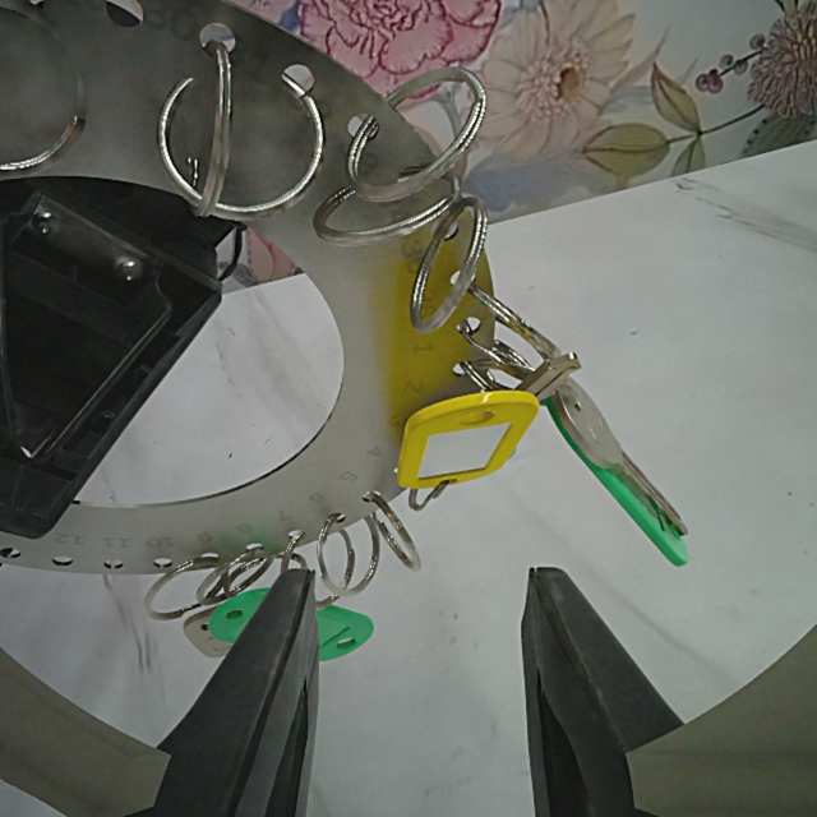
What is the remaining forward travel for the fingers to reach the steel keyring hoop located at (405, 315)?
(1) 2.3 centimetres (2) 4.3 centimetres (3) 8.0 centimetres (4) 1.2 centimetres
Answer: 2
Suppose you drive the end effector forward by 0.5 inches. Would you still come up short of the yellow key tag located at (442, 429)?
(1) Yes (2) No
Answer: 1
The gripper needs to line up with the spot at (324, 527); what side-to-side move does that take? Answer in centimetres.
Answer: left by 2.0 centimetres
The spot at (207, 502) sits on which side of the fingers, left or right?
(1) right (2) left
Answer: 2
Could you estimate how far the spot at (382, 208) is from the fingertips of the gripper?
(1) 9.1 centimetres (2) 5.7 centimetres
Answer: 2
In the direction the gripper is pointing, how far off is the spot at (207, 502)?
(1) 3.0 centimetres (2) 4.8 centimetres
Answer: 2
